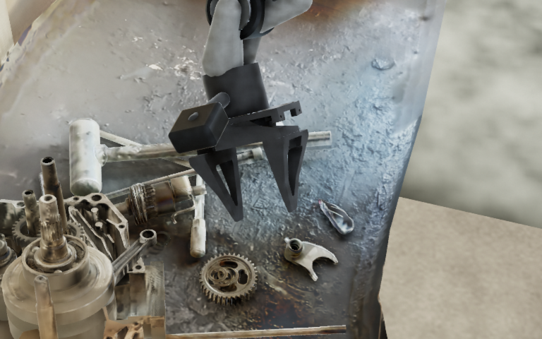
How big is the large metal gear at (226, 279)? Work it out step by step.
Actual size ~ 6.7 cm
Opposite edges: (199, 279), (258, 279)
Apparent size = 258 - 199 = 59 px
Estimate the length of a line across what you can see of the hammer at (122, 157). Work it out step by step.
Actual size ~ 12.8 cm
Opposite edges: (69, 157), (173, 157)
Apparent size = 173 - 69 = 104 px
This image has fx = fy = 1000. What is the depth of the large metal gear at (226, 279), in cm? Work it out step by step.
Distance from the camera = focal length * actual size / apparent size = 1000 * 6.7 / 59 = 113.6 cm
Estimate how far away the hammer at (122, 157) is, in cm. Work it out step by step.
Distance from the camera = focal length * actual size / apparent size = 1000 * 12.8 / 104 = 123.1 cm
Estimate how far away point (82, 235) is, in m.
1.043
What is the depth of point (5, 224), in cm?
113.9
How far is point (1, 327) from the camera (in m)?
1.037
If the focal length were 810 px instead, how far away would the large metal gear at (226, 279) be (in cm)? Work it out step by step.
Distance from the camera = focal length * actual size / apparent size = 810 * 6.7 / 59 = 92.0 cm
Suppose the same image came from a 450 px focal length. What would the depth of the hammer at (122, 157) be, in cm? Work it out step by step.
Distance from the camera = focal length * actual size / apparent size = 450 * 12.8 / 104 = 55.4 cm
